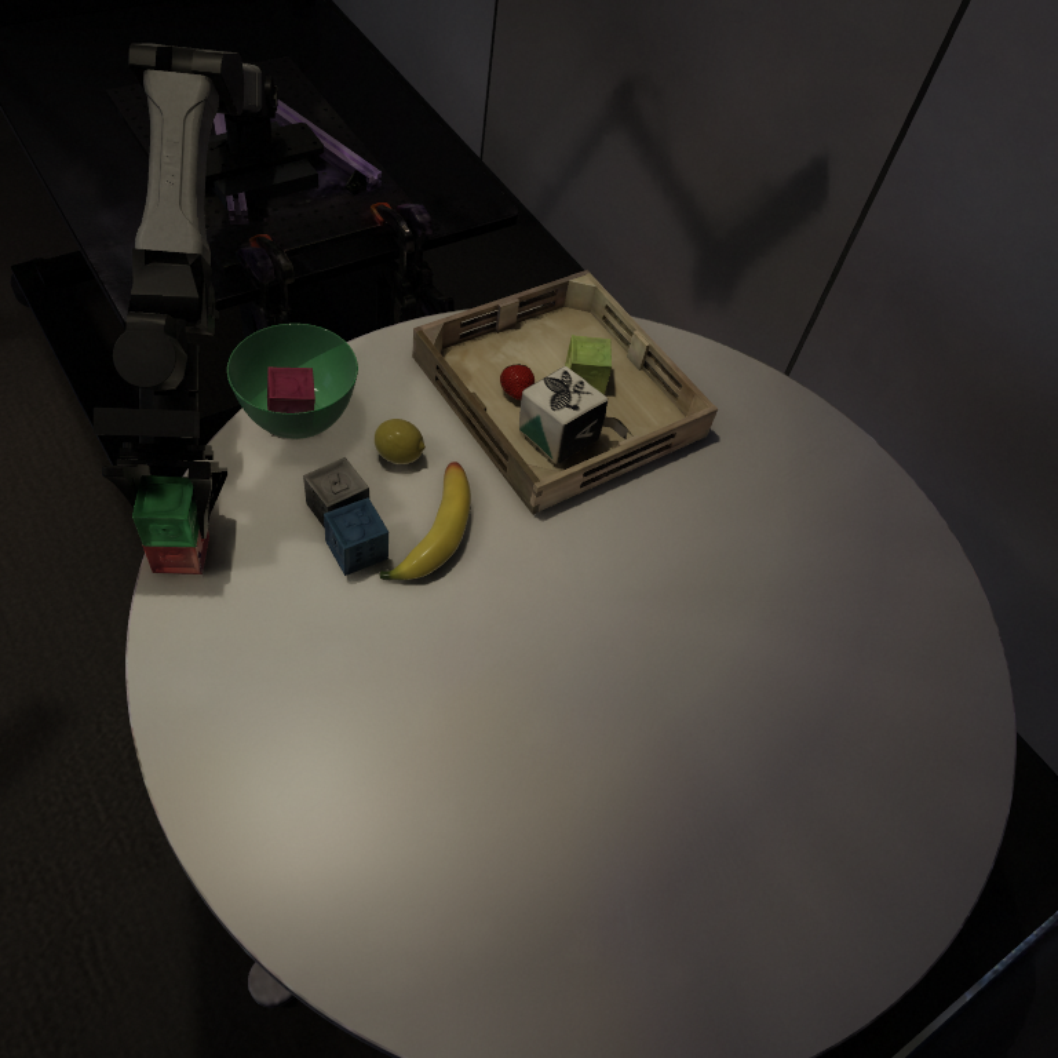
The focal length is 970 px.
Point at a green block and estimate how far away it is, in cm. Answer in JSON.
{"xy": [174, 502], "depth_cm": 99.3}
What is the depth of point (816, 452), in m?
1.297
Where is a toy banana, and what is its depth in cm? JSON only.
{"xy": [447, 543], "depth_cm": 109.5}
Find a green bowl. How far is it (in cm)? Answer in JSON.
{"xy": [324, 346], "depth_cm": 121.3}
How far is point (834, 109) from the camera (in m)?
1.731
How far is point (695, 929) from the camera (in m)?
0.914
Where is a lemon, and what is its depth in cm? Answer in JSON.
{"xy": [393, 444], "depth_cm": 115.7}
